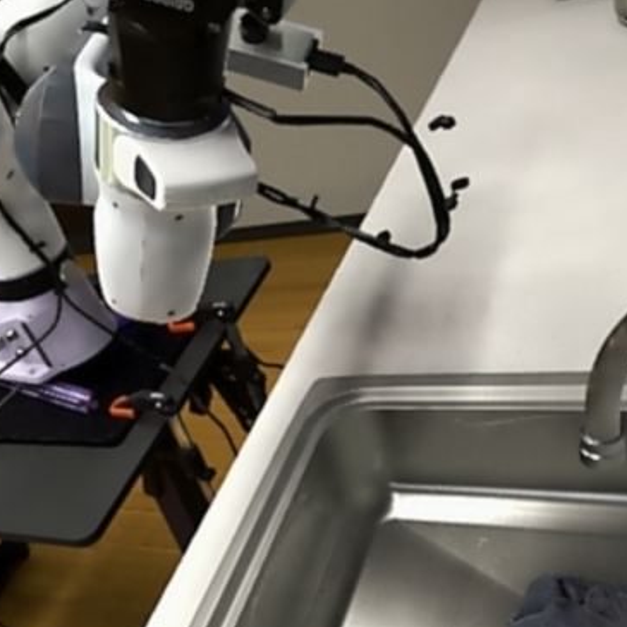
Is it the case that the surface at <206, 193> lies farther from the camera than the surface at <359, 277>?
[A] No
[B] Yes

A

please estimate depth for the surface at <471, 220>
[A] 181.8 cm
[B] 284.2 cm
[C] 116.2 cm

C

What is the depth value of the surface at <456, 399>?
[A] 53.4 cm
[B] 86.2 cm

B

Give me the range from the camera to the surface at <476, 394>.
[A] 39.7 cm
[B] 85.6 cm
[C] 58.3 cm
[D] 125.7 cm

B

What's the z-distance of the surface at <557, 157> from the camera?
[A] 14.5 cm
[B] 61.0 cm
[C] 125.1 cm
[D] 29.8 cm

C

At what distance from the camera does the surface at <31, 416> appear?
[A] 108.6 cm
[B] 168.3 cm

A

